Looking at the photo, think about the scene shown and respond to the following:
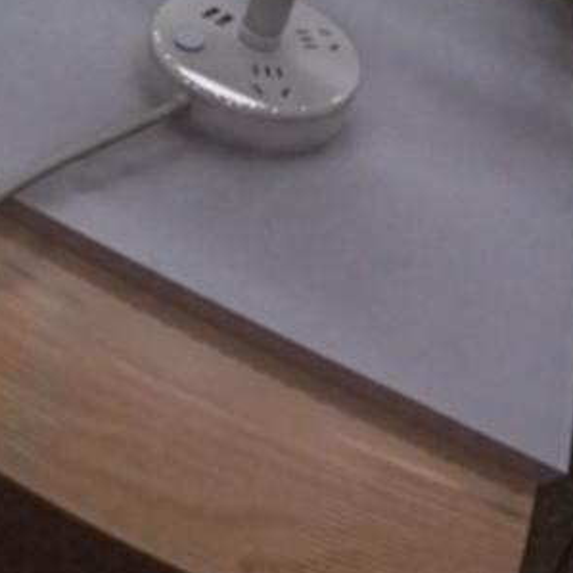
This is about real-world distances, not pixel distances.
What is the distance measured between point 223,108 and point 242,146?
0.079 ft

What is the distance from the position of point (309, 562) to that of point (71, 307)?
0.465 ft

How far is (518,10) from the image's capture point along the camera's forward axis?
481 mm

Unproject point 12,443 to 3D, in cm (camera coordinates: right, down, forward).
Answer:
(-10.2, 6.1, 20.8)

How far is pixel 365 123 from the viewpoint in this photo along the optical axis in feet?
1.07

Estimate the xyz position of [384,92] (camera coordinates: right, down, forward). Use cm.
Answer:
(6.0, -11.5, 34.9)

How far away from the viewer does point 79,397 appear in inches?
8.88

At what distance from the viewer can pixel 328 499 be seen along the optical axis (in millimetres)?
233

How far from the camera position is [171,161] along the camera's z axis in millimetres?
274

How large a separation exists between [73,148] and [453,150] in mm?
212

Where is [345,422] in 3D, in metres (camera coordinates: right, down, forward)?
(0.026, 0.058, 0.253)

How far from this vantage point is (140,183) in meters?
0.26

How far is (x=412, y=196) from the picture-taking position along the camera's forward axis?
307 mm

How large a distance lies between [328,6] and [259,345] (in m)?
0.26

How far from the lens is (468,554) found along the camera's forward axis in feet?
0.77

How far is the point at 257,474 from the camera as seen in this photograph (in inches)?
9.09
